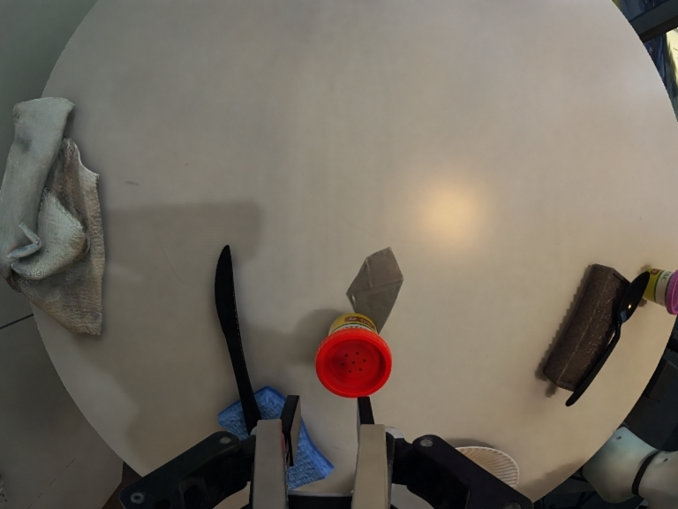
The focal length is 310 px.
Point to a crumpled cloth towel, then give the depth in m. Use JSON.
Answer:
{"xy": [40, 224], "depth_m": 0.191}

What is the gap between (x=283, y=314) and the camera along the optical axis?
0.808 ft

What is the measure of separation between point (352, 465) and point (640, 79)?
0.571 metres

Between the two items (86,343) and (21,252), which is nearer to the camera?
(21,252)

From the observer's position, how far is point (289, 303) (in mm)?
245

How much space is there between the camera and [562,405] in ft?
0.854

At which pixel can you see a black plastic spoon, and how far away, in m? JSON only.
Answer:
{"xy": [634, 297], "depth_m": 0.207}

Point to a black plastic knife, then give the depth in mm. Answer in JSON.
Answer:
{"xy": [228, 311], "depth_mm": 236}

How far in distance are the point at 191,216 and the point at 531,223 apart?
292 mm

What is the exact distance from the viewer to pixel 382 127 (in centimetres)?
22.4

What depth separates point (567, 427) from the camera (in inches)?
10.46

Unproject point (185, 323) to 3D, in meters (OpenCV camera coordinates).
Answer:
(-0.138, 0.062, 0.249)

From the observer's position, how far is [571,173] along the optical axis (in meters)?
0.225

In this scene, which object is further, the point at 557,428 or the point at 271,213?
the point at 557,428

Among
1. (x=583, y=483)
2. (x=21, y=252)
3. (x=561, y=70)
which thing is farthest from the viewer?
(x=583, y=483)

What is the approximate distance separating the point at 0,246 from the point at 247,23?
304 millimetres

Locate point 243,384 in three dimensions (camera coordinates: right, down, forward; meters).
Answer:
(-0.080, 0.108, 0.233)

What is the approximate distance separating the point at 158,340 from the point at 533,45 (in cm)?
46.2

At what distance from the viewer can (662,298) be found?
0.662 ft

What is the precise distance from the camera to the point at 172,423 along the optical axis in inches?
10.51
